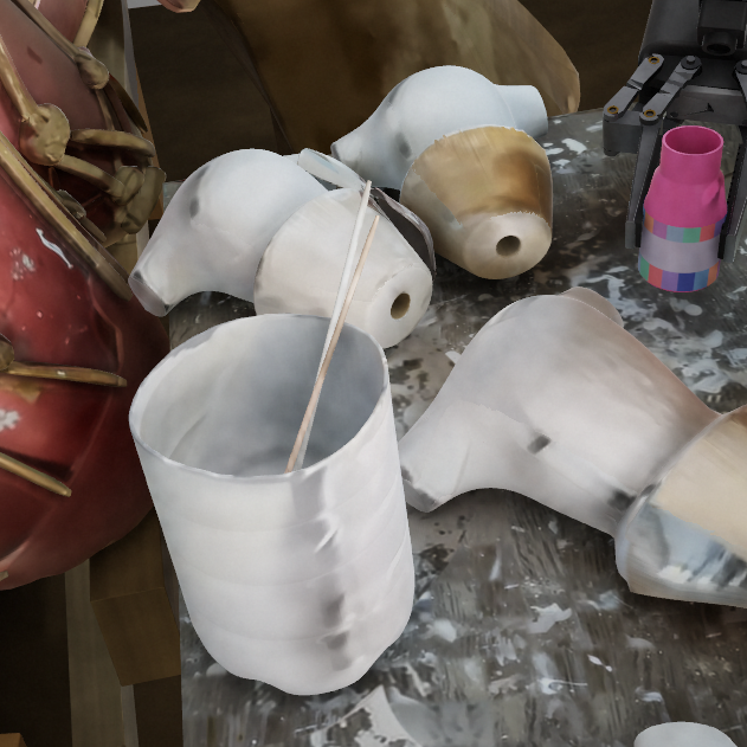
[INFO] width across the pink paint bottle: 4.0 cm.
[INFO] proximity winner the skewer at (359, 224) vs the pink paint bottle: The skewer.
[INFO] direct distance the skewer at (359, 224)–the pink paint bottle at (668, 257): 21.2 cm.
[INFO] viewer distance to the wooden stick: 46.0 cm.
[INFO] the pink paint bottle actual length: 8.4 cm.
